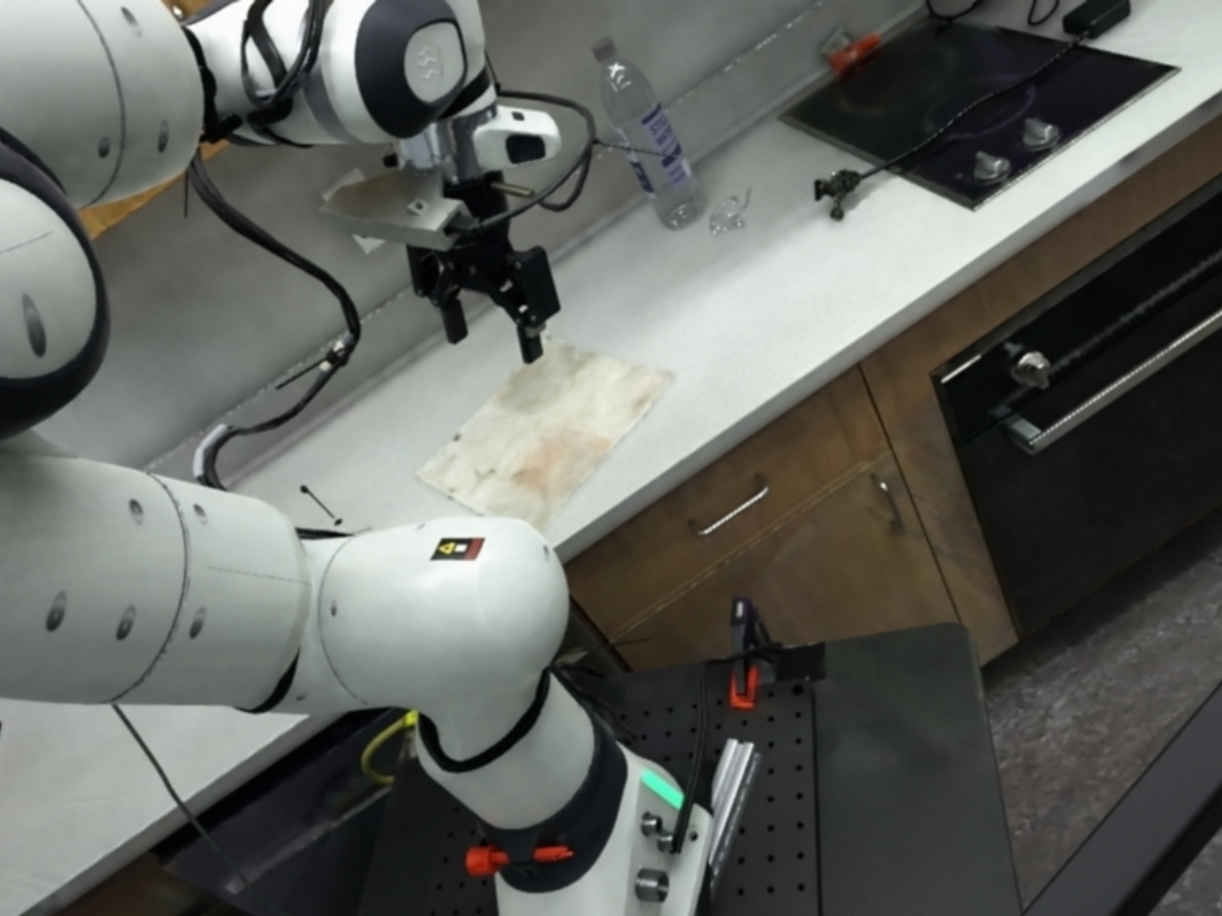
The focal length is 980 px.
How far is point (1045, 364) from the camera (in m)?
1.243
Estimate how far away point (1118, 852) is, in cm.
29.2
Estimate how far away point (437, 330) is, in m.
1.625
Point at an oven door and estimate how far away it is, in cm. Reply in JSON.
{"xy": [1088, 466], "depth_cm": 142.3}
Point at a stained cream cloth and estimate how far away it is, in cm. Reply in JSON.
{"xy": [526, 459], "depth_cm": 128.9}
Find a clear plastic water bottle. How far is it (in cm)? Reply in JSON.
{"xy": [675, 197], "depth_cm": 144.8}
